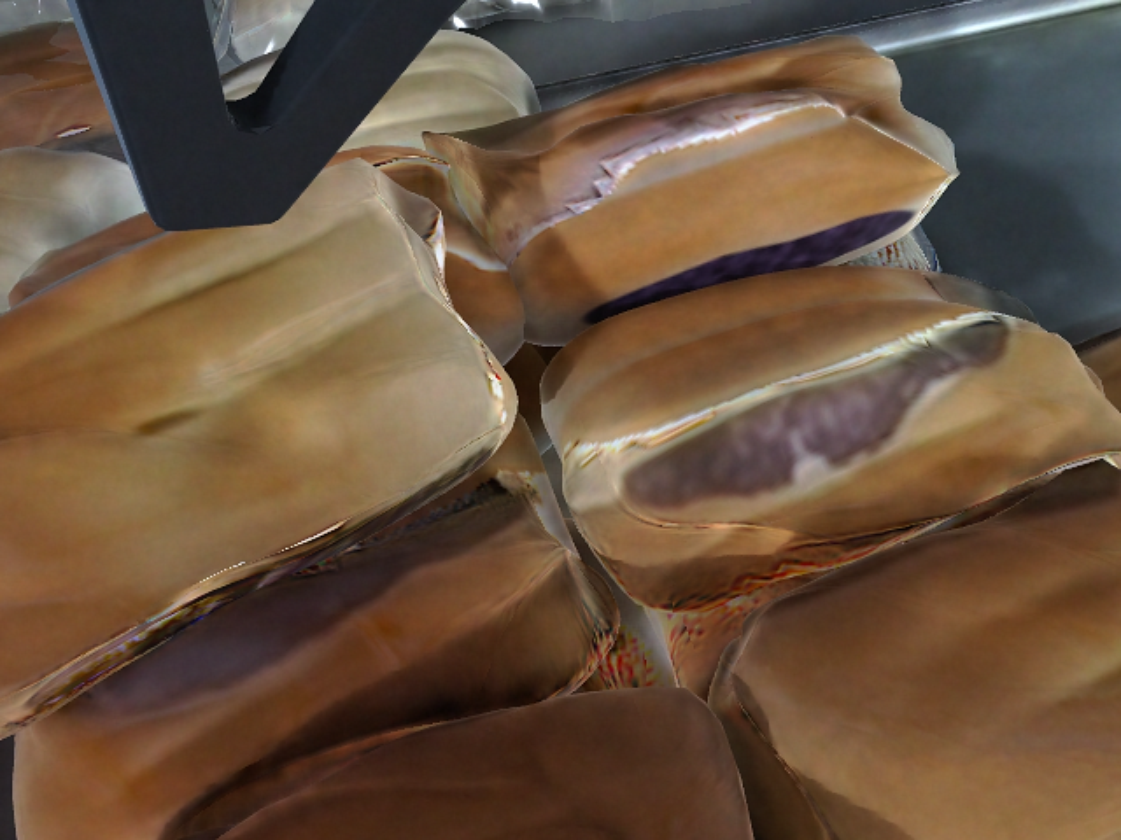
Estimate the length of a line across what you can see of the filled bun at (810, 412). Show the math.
True span ~ 10.3 cm
Edges: (564, 496), (1049, 332)
Span in pixels = sqrt((1049 - 564)**2 + (496 - 332)**2) = 512 px
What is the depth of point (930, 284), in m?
0.240
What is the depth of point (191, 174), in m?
0.107
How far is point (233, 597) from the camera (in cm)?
17.2
